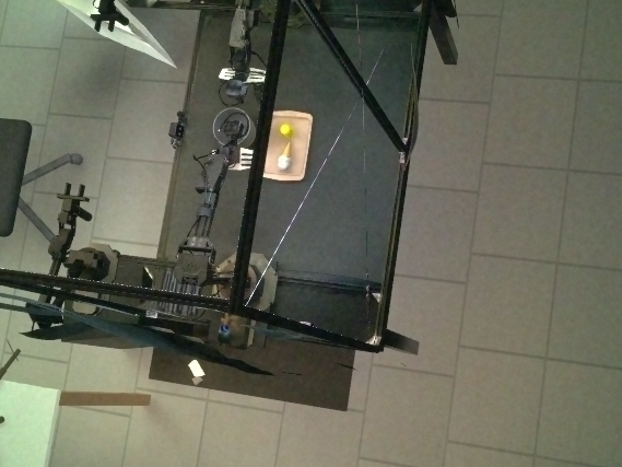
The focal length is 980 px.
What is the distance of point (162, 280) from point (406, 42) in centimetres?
107.6

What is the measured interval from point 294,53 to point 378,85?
0.304 meters

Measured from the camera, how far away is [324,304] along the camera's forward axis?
2991mm

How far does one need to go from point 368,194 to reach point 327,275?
278mm

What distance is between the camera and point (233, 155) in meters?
2.765

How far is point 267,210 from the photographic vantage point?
10.130 feet

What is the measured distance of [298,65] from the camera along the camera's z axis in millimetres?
3142

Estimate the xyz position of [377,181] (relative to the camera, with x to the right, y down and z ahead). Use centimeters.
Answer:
(20.4, -16.1, 301.1)

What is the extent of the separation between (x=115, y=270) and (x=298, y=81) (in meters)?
0.848

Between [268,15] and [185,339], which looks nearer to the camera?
[268,15]

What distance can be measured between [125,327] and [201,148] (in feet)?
2.293

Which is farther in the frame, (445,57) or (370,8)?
(445,57)

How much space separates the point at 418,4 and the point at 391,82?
0.853 ft

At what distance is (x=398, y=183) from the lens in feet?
9.772

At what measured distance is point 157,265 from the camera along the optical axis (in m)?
3.134

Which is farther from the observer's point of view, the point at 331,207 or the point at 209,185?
the point at 331,207

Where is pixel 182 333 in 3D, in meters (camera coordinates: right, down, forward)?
(-0.497, 0.384, 3.778)

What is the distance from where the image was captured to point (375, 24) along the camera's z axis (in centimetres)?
309.9

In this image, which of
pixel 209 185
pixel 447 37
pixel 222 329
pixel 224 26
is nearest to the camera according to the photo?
pixel 209 185

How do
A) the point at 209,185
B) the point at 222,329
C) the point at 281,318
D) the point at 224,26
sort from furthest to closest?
the point at 224,26 → the point at 222,329 → the point at 209,185 → the point at 281,318

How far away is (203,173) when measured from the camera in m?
2.715

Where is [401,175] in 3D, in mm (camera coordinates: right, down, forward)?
(274, -175, 2974)

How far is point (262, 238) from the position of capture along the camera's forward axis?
3.076 meters
